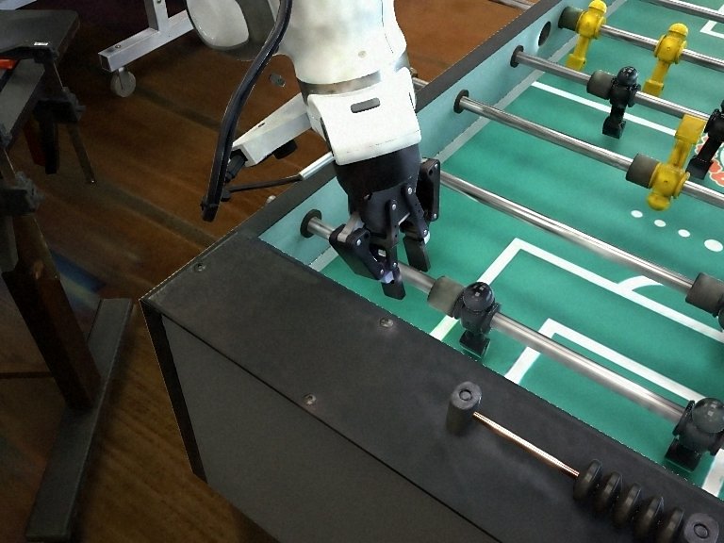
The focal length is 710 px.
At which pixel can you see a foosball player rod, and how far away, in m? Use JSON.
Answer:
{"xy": [468, 306], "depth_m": 0.622}

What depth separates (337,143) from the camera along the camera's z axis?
1.623 feet

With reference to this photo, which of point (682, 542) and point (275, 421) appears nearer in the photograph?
point (682, 542)

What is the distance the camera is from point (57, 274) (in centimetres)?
102.4

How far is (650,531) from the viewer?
1.433 feet

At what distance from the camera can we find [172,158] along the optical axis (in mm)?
2179

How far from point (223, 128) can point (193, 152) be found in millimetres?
1837

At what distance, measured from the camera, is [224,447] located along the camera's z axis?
2.264 feet

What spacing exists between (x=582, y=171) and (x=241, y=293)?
524 millimetres

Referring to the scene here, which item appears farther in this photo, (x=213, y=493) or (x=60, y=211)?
(x=60, y=211)

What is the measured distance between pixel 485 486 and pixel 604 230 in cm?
45.7

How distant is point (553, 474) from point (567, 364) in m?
0.135

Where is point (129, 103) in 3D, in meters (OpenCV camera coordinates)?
(-0.788, -0.570, 2.399)

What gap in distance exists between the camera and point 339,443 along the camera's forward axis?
0.525m

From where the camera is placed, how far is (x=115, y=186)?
2080 millimetres

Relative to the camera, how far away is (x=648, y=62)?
1129 millimetres

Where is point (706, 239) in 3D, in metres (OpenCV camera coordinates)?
(0.405, -0.037, 0.831)
